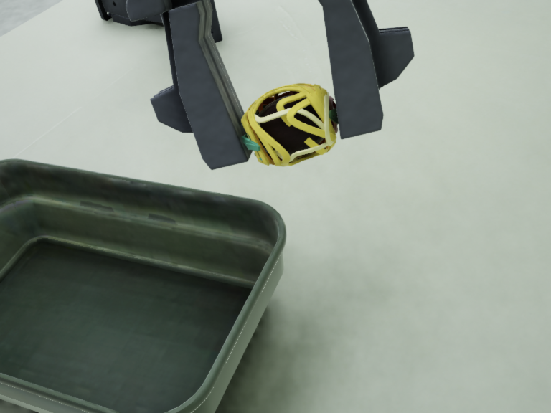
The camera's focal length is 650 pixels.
Prompt: Is the spot at pixel 292,101 more distant from the camera than 10 cm?
(1) Yes
(2) No
Response: 1

Prompt: is the spot at pixel 514,358 further away than 10 cm from cam
(1) Yes
(2) No
Response: 1

Prompt: How much distance separates the camera from the spot at pixel 513,192?
(1) 32.7 cm
(2) 63.6 cm
(3) 16.9 cm
(4) 123.7 cm
Response: 1

Prompt: I'm wondering how far the spot at pixel 422,315 is from the spot at pixel 292,101.
(1) 6.8 cm
(2) 11.4 cm
Response: 2

Prompt: Distance of the spot at pixel 531,179 from the lens?
(1) 21.6 cm
(2) 33.2 cm
Response: 2

Prompt: What is the depth value of the spot at pixel 320,231?
(1) 32.7 cm
(2) 6.3 cm
(3) 10.9 cm
(4) 18.9 cm
Response: 1

Prompt: How much distance lies between the spot at pixel 320,231 and the spot at pixel 514,358, point to point?
(1) 11.0 cm
(2) 78.1 cm
(3) 40.6 cm
(4) 21.1 cm
Response: 1

Prompt: How far off is the spot at pixel 121,326 from whoever took this picture?
(1) 29.8 cm
(2) 19.1 cm
(3) 46.4 cm
Response: 1

